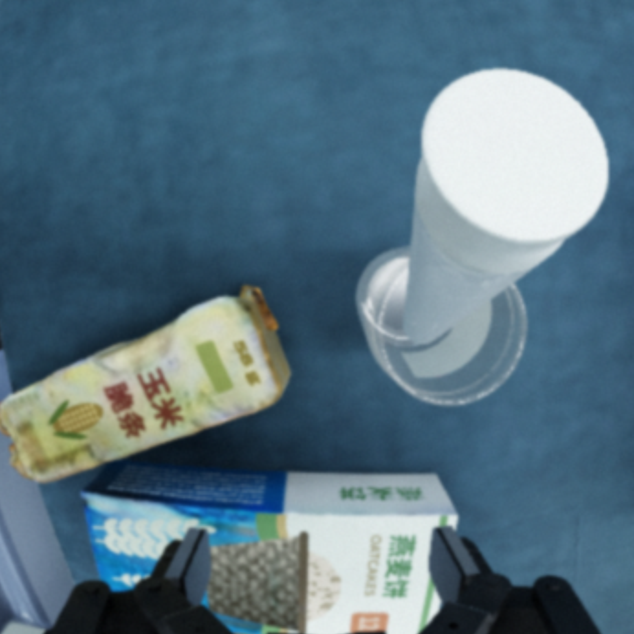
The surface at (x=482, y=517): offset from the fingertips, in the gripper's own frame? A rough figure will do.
Right 4 inches; down 2 inches; forward 4 inches.
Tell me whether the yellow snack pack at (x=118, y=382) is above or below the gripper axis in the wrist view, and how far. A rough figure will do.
Up 2 inches.
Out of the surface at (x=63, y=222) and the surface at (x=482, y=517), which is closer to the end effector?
The surface at (x=482, y=517).
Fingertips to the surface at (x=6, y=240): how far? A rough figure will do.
11 inches.
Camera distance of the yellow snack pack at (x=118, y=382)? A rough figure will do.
9 inches.
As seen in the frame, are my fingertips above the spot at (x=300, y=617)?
Yes.
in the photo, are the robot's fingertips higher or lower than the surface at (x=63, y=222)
Lower.
